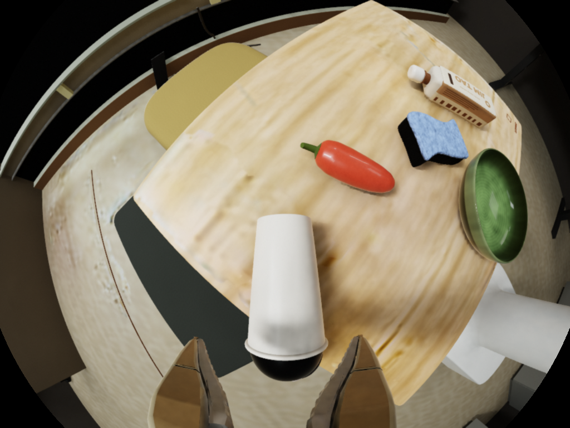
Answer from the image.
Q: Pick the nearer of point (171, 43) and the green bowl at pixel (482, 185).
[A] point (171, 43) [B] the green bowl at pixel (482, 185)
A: [B]
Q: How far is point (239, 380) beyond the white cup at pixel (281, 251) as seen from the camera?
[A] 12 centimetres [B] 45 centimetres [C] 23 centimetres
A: [B]
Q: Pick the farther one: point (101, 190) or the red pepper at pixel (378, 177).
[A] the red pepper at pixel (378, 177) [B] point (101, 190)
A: [B]
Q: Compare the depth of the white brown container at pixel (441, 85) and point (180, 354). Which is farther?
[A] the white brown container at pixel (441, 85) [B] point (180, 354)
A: [A]
